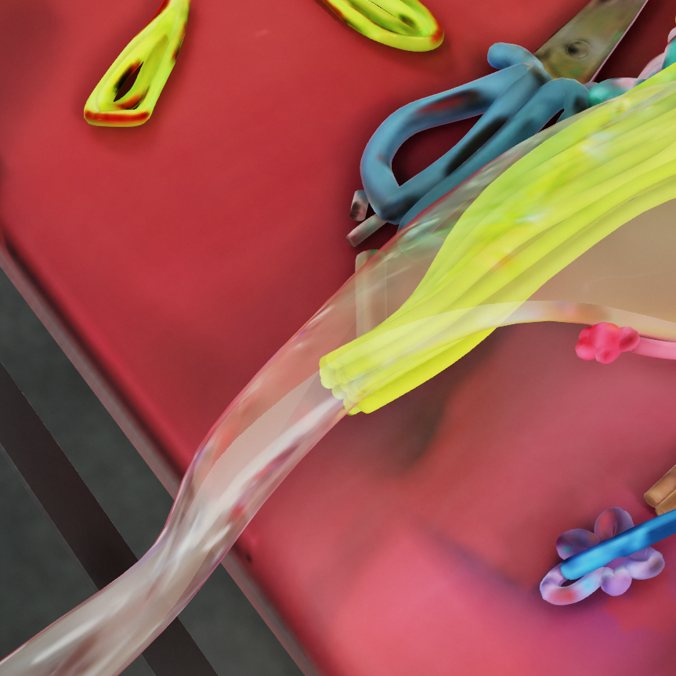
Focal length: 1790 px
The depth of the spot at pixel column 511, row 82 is 693 millimetres.
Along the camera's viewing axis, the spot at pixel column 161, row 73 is 717 millimetres out.
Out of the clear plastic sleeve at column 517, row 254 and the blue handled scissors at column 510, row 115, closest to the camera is the clear plastic sleeve.
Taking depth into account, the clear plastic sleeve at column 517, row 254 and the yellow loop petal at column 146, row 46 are 220 millimetres apart.
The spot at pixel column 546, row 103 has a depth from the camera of 684 millimetres.
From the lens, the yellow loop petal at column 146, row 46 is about 720 millimetres away.
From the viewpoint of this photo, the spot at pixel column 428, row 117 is 689 millimetres away.
